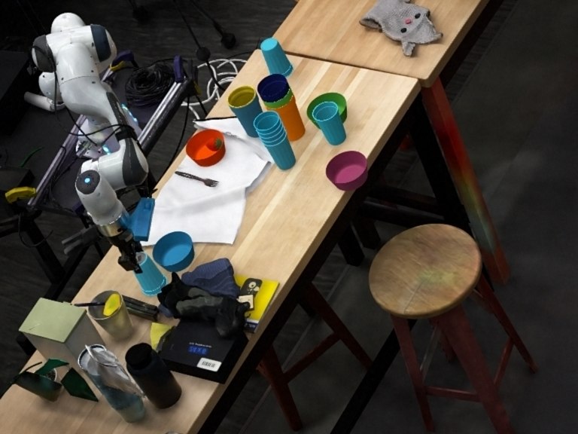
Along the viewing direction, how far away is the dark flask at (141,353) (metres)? ~3.90 metres
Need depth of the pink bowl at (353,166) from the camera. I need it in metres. ~4.36 metres
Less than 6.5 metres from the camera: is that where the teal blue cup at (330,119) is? yes
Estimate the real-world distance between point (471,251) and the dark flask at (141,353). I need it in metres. ~1.08 metres
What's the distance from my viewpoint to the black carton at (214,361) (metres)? ~3.99 metres
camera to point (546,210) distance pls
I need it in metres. ~5.36 metres
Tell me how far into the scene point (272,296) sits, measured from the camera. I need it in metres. ~4.14 metres
